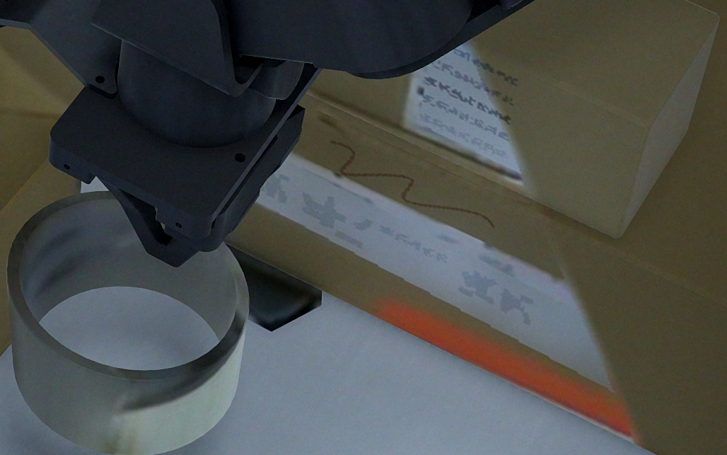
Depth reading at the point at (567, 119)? Roughly 114.7 centimeters
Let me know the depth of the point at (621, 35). Roughly 115.4 centimeters
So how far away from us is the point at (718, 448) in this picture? Roughly 123.9 centimeters
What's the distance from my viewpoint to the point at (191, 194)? Roughly 98.9 centimeters
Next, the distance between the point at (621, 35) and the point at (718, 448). Roughly 19.9 centimeters
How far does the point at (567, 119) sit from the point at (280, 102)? Roughly 17.0 centimeters
